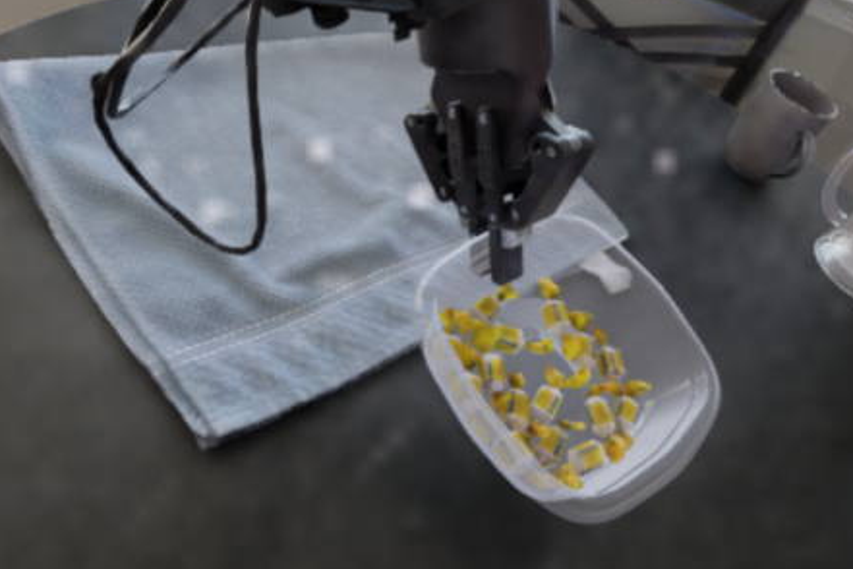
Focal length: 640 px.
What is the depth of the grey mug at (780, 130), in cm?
72.9
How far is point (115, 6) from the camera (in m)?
0.571
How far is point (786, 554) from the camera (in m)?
0.453
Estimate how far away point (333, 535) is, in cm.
35.5
